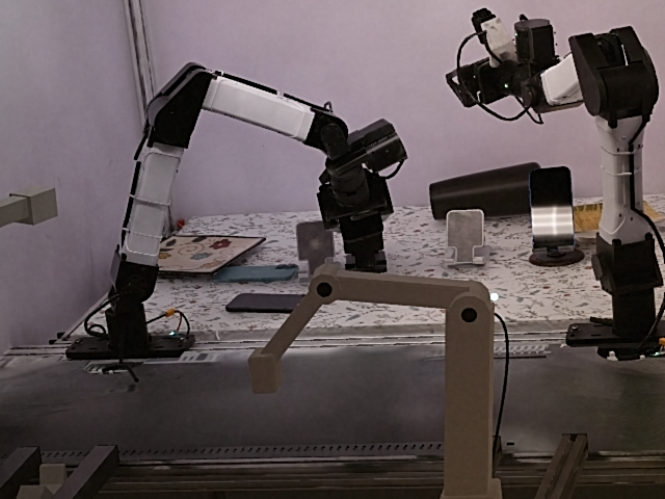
the black phone near [241, 300] depth from viewpoint ... 3.0 m
more distant: the teal phone near [240, 273] or the spot at [579, 73] ... the teal phone near [240, 273]
estimated 3D distance, the black phone near [241, 300] to the phone stand near [568, 254] ... 0.6 m
